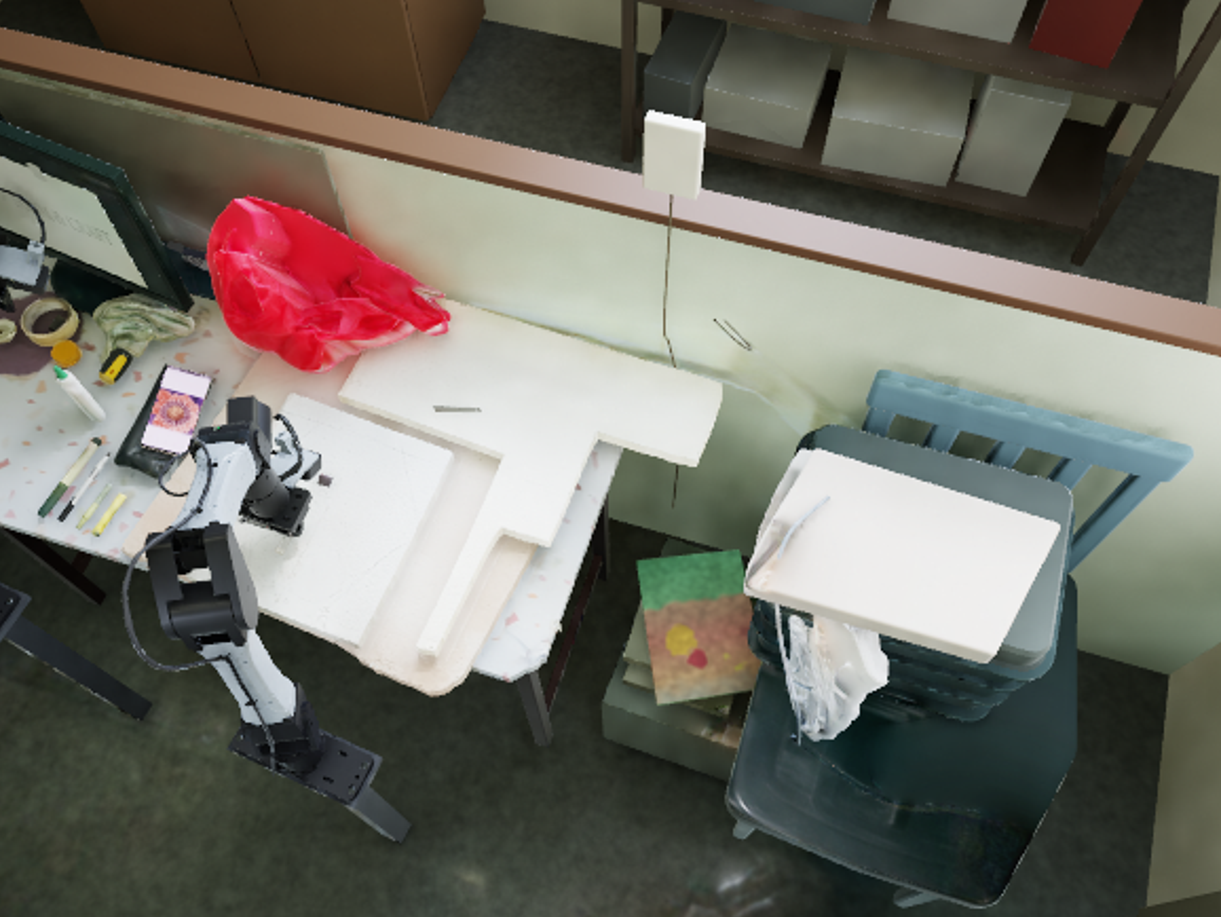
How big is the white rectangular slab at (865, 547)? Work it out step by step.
Real size ≈ 35.3 cm
Edges: (773, 519), (1024, 596)
Apparent size = √((1024 - 773)² + (596 - 519)²) = 263 px
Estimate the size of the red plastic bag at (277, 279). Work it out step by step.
Real size ≈ 31.5 cm
Edges: (209, 242), (392, 342)
Apparent size = √((392 - 209)² + (342 - 242)²) = 209 px
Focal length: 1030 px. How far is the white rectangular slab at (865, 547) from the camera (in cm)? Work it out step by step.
Distance = focal length × real size / apparent size = 1030 × 35.3 / 263 = 138.2 cm
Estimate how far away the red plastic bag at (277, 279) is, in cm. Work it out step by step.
Distance = focal length × real size / apparent size = 1030 × 31.5 / 209 = 155.2 cm
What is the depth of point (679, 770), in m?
2.113
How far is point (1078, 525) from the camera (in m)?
1.786
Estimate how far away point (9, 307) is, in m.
1.664
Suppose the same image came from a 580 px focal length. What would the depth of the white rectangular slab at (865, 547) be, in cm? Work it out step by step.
Distance = focal length × real size / apparent size = 580 × 35.3 / 263 = 77.8 cm
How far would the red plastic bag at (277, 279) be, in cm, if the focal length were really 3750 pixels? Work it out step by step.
Distance = focal length × real size / apparent size = 3750 × 31.5 / 209 = 565.2 cm
